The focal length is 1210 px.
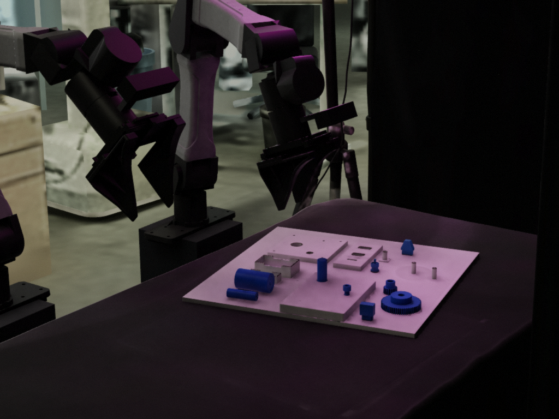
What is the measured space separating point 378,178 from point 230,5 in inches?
60.95

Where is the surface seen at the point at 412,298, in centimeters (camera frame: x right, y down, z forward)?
(20.8, 13.8, 187.8)

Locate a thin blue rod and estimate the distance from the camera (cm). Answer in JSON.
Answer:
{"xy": [239, 295], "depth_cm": 189.9}

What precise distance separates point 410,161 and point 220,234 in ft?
3.97

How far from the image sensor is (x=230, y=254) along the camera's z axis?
2.13m

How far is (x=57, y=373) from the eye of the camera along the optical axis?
1.67 meters

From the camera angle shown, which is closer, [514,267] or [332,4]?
[514,267]

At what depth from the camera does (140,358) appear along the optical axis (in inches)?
67.48

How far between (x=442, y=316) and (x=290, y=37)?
1.631 ft

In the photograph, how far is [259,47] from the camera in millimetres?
1889

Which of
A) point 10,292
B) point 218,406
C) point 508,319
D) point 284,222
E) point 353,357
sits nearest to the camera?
point 218,406

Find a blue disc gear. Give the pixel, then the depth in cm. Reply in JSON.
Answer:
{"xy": [413, 305], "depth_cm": 184.8}

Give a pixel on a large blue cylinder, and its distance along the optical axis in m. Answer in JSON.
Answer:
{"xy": [248, 277], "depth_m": 1.925}

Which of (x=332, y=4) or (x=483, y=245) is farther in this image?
(x=332, y=4)

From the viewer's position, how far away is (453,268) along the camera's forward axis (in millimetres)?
2031

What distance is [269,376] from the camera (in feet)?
5.43

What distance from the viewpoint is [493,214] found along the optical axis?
3052 mm

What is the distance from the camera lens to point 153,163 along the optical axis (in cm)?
168.3

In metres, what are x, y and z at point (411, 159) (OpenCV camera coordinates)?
(0.366, -0.140, 3.351)

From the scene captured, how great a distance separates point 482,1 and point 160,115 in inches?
63.14
